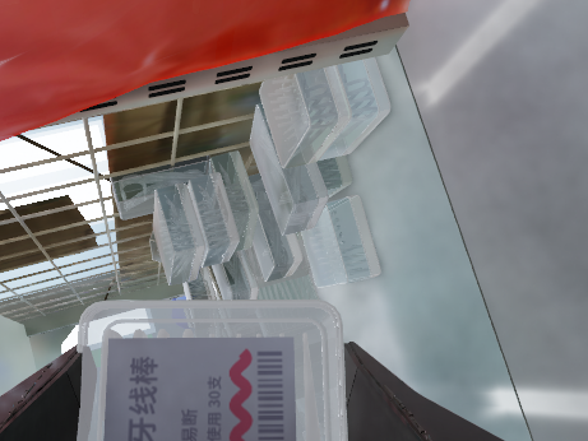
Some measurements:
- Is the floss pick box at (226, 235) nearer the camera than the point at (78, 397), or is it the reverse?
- The point at (78, 397)
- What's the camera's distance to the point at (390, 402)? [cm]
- 11 centimeters
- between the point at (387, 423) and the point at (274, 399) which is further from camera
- The point at (274, 399)
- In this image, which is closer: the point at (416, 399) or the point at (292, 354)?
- The point at (416, 399)
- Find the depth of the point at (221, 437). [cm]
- 13 centimeters
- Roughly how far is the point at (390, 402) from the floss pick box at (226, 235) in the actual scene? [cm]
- 38 centimeters
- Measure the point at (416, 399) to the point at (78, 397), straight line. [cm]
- 7 centimeters
